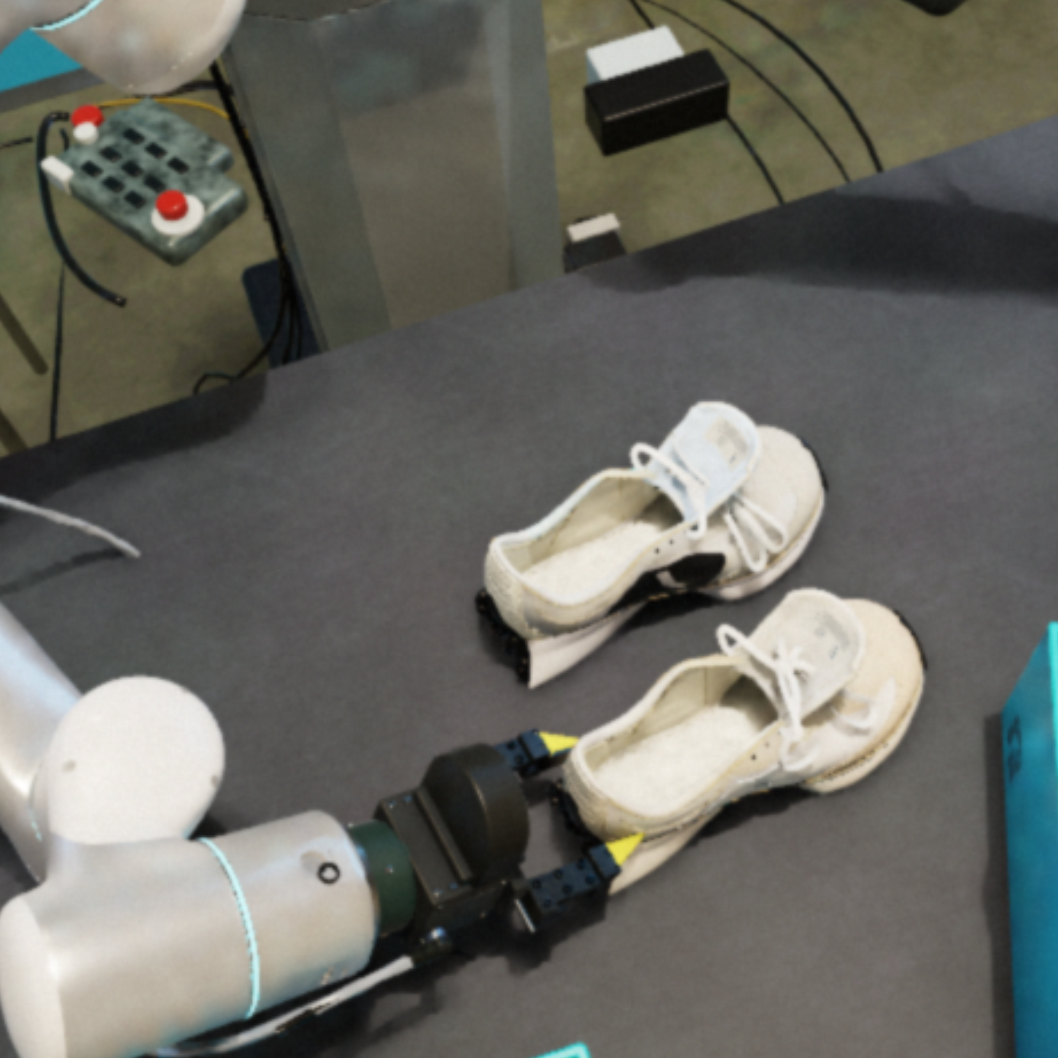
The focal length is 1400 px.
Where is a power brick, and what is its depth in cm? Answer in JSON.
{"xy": [689, 104], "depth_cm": 243.9}
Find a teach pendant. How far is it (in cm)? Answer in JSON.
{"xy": [189, 180], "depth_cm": 244.5}
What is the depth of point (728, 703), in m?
1.003
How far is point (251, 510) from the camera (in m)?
1.144
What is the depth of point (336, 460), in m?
1.164
